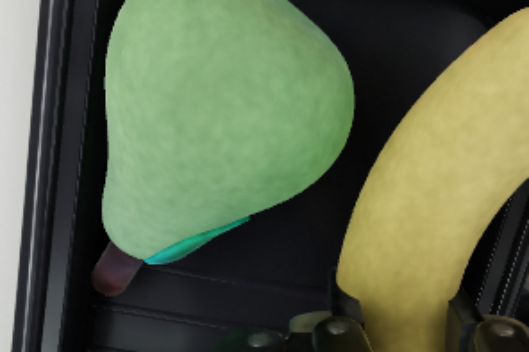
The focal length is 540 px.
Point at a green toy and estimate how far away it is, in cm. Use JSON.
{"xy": [233, 97], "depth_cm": 11.1}
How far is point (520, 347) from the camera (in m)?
0.120
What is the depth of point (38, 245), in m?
0.155
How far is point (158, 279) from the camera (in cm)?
18.8
